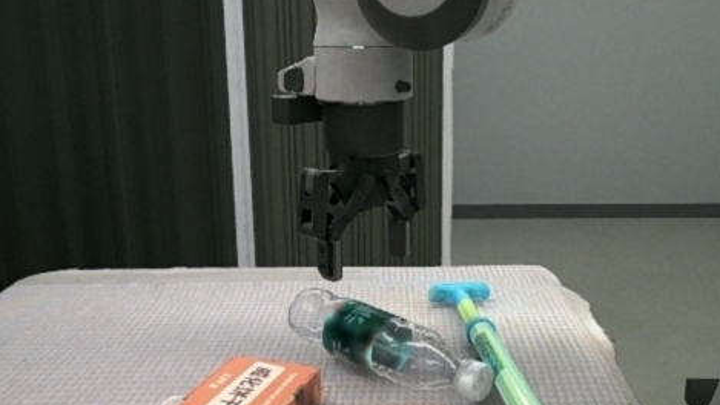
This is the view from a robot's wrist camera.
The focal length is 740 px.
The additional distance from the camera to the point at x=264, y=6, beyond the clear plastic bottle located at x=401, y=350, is 0.87m.
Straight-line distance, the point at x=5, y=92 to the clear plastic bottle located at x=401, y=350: 1.05m.
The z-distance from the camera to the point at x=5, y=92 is 1.39m.
